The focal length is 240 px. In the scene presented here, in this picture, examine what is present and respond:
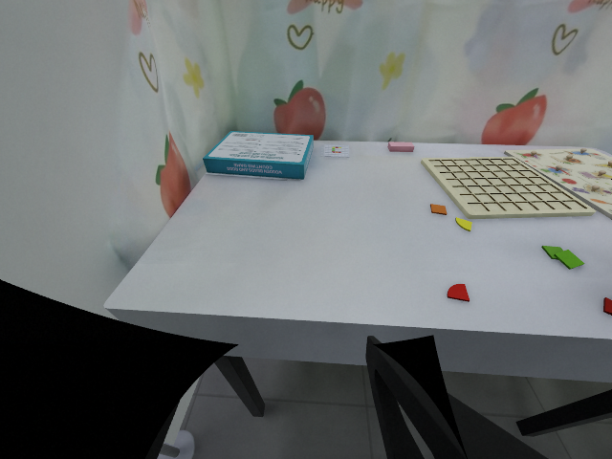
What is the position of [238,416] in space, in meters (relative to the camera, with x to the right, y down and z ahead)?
(-0.227, 0.629, 0.802)

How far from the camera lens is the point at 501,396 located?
2.758 feet

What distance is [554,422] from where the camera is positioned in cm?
66.3

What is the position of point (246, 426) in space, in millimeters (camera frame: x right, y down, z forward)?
(-196, 647, 782)

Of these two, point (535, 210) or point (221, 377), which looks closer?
point (535, 210)

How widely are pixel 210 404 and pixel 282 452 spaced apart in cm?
28.5

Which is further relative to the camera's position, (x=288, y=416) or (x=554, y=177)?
(x=288, y=416)

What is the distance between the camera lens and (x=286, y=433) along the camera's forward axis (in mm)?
769

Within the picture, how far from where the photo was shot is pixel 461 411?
0.064 m

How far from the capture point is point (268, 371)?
2.961ft

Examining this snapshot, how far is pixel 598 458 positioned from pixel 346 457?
761 millimetres

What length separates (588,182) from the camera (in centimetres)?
48.2

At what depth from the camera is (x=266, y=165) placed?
1.636ft

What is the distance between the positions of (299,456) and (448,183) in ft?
2.888

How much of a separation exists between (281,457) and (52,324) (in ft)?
3.263

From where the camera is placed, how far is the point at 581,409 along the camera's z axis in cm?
59.6

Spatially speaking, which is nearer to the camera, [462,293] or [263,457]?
[462,293]
